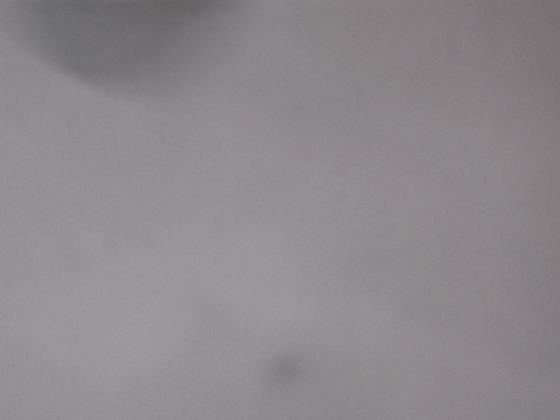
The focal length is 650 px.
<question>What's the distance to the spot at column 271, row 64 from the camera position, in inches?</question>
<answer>About 8.9 inches.</answer>
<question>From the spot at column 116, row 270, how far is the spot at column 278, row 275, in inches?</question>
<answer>About 2.4 inches.</answer>
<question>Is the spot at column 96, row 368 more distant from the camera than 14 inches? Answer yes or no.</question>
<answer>No.</answer>
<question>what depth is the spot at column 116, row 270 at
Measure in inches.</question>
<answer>About 9.6 inches.</answer>
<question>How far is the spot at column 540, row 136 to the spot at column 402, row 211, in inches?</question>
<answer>About 2.2 inches.</answer>
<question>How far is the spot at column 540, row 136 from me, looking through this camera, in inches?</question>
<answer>About 9.3 inches.</answer>
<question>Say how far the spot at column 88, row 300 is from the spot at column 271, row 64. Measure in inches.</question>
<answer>About 4.4 inches.</answer>
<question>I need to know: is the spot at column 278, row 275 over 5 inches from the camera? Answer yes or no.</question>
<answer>Yes.</answer>
